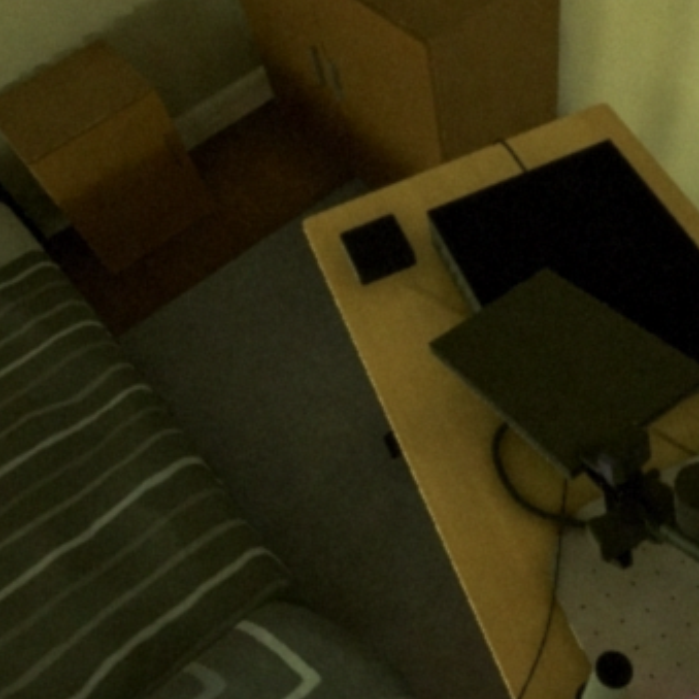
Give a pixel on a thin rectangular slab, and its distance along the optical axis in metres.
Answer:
(543, 365), 1.008 metres

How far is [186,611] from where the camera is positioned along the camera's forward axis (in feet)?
5.316

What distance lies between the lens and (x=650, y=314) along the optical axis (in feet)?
3.604

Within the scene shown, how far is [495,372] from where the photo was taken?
103.2 centimetres

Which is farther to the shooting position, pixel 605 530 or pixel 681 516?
pixel 605 530

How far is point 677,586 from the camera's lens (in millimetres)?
946

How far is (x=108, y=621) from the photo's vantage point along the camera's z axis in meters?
1.640

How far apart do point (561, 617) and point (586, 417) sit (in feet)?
0.930

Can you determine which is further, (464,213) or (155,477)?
(155,477)

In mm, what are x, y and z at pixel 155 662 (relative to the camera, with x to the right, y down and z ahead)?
(-409, 666, 1569)

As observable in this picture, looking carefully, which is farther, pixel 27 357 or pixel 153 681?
pixel 27 357

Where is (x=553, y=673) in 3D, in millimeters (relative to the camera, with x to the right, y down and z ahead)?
(268, 426, 926)

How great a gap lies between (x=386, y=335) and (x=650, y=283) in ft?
1.442

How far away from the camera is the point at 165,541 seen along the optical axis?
171.5 cm

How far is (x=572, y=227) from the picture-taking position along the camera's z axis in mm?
1223

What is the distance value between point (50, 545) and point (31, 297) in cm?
79.8

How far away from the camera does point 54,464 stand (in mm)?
1912

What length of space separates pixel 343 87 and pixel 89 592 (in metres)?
1.650
